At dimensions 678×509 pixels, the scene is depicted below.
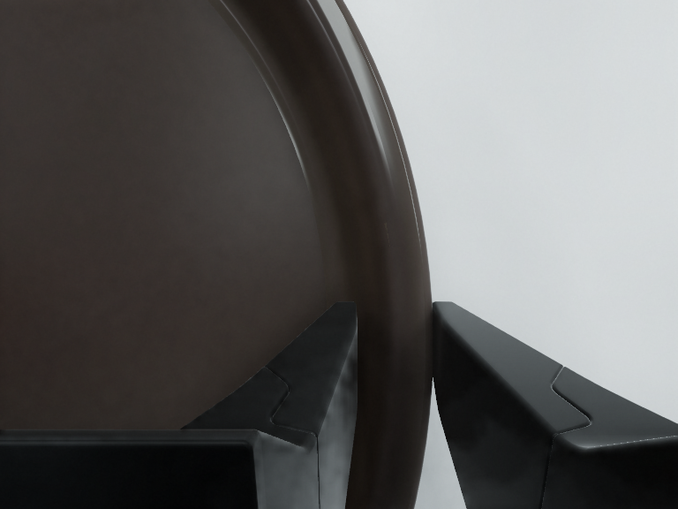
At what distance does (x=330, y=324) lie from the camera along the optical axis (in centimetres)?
9.0

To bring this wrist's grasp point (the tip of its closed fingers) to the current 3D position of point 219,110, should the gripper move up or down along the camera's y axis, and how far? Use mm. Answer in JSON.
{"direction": "up", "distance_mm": 47}

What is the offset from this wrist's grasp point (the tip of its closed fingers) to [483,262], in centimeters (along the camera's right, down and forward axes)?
(3.6, -1.2, 5.9)

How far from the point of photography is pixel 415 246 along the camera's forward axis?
10.1 cm

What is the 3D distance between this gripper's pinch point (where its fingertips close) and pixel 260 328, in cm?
2.8

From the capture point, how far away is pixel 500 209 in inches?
6.61

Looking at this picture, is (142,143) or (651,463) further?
(142,143)

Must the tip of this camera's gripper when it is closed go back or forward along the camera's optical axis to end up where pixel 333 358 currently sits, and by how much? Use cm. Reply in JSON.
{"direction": "back", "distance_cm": 3.2}

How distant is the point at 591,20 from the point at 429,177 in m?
0.072

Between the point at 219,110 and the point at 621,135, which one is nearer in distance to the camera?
the point at 219,110

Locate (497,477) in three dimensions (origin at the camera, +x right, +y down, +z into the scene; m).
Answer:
(0.021, 0.029, 0.071)

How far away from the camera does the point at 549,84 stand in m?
0.170

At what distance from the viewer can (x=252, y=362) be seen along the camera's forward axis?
0.384 ft

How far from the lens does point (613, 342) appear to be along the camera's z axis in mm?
164

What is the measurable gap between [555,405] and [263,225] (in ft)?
0.245

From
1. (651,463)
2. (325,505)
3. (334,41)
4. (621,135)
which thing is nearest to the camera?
(651,463)

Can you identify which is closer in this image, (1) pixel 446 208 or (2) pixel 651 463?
(2) pixel 651 463

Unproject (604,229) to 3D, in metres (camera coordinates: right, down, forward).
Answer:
(0.083, -0.008, 0.167)

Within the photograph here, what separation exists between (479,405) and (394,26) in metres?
0.135

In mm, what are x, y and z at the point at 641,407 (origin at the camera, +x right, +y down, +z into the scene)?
(34, 17, 60)

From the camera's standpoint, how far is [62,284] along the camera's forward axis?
0.119 m

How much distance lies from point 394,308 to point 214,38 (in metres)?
0.074

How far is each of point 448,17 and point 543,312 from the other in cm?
9.8

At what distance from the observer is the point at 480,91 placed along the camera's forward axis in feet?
0.559

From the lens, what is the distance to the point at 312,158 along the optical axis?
0.119 meters

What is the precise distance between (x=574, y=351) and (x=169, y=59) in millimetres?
140

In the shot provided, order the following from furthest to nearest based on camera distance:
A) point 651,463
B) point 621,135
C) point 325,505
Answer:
point 621,135, point 325,505, point 651,463
